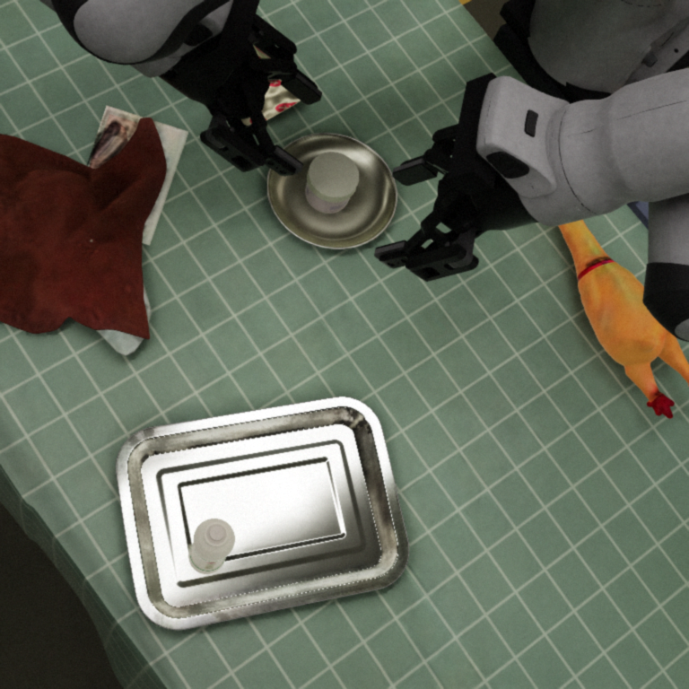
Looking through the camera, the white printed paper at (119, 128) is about 117.1 centimetres away.
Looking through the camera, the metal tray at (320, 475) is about 108.3 centimetres away.
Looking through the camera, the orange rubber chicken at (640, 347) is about 113.0 centimetres away.
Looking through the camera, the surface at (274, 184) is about 117.7 centimetres away.
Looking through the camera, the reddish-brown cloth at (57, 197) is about 108.9 centimetres away.
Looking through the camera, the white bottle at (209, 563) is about 97.7 centimetres away.
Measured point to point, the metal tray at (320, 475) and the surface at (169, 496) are 14.6 centimetres apart.
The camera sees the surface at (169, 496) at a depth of 104.7 centimetres.
